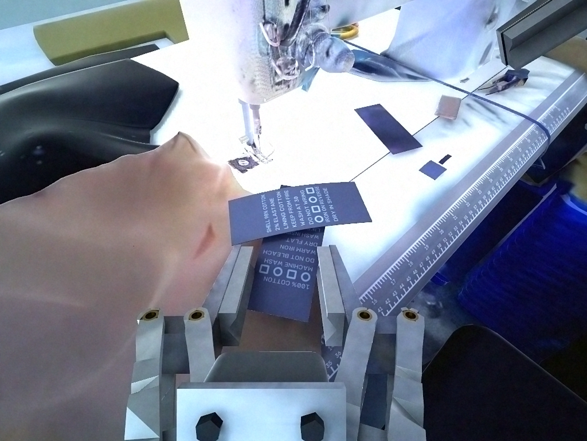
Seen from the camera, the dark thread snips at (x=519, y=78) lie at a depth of 41.0 centimetres.
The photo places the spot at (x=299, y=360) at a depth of 6.0 centimetres.
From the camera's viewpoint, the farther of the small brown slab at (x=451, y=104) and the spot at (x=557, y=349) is the spot at (x=557, y=349).
